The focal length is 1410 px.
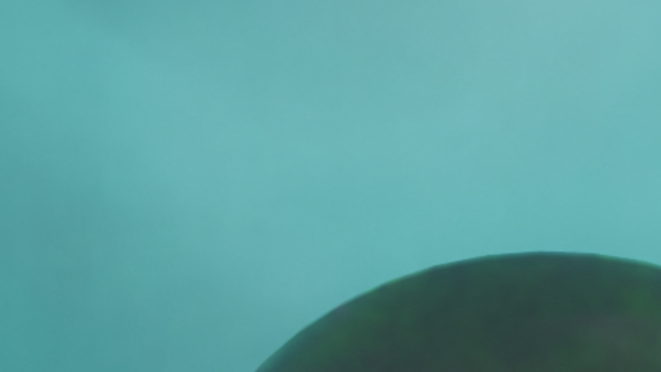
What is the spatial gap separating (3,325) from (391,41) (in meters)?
0.060

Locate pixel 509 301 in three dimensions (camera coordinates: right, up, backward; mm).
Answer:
(10, -6, -78)

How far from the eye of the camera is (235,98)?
158 millimetres

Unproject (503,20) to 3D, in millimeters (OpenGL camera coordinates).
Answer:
(19, 18, -151)

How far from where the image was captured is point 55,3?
15.6 cm

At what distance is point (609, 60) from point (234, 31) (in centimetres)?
4.1

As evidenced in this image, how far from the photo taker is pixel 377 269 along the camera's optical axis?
16.6 centimetres

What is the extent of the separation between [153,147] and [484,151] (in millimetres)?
38

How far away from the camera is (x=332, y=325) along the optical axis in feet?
0.277

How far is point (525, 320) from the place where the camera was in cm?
7.6

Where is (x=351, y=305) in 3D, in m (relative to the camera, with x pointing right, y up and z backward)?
(0.001, -0.007, -0.086)

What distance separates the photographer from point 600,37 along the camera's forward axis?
15.0 centimetres

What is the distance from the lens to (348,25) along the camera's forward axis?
15.3 cm

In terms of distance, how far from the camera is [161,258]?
16.8 cm

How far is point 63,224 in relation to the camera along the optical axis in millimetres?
168
